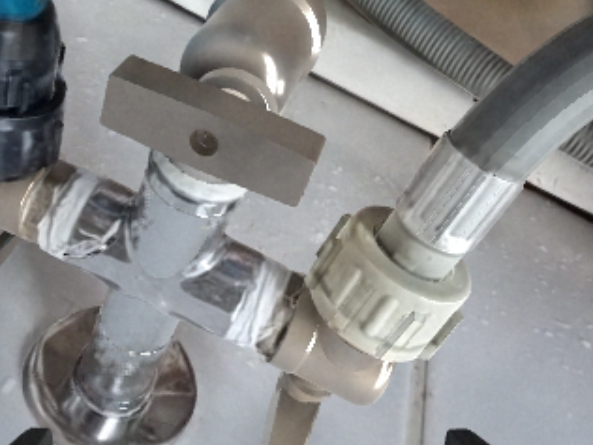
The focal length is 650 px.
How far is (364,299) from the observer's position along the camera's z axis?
0.478 ft

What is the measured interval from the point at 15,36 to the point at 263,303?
82mm

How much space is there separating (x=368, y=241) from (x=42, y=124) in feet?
0.256

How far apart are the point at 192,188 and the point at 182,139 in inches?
0.99

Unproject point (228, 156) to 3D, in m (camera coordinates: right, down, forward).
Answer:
(-0.012, -0.011, 0.110)

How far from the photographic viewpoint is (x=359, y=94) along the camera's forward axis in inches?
16.22

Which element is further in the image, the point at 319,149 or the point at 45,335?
the point at 45,335

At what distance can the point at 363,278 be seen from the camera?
0.478ft

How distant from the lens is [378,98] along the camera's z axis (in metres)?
0.411

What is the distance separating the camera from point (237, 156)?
11.0 centimetres

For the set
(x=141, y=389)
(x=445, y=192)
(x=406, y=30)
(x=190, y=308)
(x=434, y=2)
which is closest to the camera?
(x=445, y=192)

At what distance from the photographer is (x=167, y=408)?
0.667 feet

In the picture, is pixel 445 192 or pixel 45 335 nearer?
pixel 445 192

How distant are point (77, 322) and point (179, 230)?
0.087 meters

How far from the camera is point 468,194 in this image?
135 millimetres

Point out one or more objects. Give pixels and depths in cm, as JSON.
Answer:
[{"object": "tap handle", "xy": [151, 115], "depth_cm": 10.9}, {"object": "valve handle", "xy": [301, 415], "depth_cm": 18.3}, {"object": "chrome wall tap", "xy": [117, 406], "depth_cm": 19.4}, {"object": "grey ribbed drain hose", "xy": [408, 15], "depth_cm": 38.9}]

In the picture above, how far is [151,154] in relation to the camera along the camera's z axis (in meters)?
0.139

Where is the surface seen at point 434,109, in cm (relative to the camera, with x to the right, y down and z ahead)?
(8.4, -6.9, 40.7)
